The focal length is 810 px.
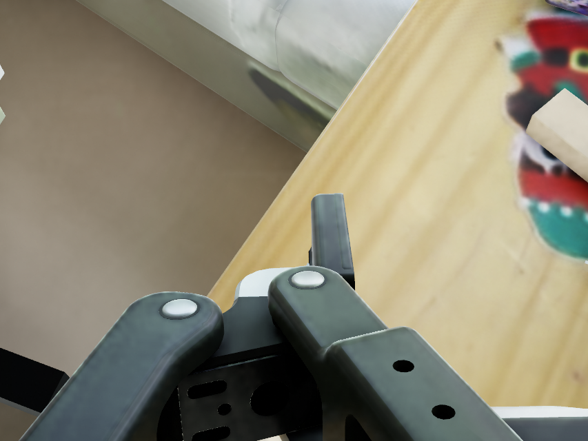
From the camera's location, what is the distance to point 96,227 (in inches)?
58.24

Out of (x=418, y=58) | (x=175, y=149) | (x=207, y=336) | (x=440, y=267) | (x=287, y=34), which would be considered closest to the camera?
(x=207, y=336)

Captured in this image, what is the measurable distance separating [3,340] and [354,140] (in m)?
1.15

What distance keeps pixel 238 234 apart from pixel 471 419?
138.0 cm

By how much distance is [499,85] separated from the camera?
396 mm

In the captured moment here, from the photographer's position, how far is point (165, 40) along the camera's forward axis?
5.072 feet

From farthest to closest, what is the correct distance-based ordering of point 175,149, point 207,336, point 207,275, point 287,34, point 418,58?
point 175,149, point 207,275, point 287,34, point 418,58, point 207,336

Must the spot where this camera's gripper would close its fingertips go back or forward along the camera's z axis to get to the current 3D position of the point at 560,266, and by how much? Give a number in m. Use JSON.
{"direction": "forward", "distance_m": 0.181}

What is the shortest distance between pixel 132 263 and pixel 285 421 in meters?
1.35

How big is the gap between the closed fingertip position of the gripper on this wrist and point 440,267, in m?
0.18

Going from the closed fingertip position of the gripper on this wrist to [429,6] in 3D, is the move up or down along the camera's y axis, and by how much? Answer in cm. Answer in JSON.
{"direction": "up", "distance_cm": 11.3}

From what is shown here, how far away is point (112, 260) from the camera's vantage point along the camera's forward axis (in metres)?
1.44

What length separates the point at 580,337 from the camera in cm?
33.2

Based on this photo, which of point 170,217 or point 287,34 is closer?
point 287,34

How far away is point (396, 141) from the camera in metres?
0.38

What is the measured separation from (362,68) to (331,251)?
1.04 metres

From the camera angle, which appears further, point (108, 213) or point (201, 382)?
point (108, 213)

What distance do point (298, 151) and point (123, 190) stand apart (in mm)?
336

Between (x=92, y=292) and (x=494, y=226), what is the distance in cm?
115.2

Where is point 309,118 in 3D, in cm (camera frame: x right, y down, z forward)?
(2.6, -17.5, 138.2)

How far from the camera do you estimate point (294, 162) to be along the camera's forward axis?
60.20 inches

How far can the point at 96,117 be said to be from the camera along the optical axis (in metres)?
1.60

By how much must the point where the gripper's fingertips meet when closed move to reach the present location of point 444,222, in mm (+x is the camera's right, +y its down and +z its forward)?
(30, 0, 192)

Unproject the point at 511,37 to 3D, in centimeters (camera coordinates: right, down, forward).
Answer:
(11.2, -9.4, 41.1)

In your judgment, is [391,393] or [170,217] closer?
[391,393]

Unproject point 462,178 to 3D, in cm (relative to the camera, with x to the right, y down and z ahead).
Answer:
(7.7, -1.9, 37.0)

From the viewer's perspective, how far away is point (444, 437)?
8.0cm
